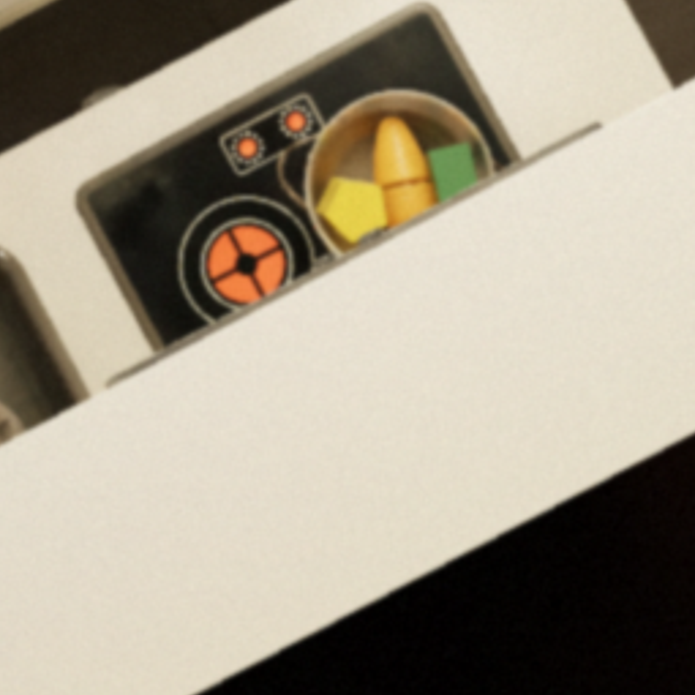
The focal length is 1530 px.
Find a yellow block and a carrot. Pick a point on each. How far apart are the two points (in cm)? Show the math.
Yellow block: at (344, 216), depth ≈ 98.2 cm
Carrot: at (391, 156), depth ≈ 99.3 cm
Difference across the image ≈ 5.0 cm
Depth difference = 99.3 - 98.2 = 1.1 cm
Distance = √(difference across the image² + depth difference²) = √(5.0² + 1.1²) = 5.1 cm
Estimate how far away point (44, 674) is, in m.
0.628
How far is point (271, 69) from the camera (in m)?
1.039
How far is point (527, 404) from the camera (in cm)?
62.6
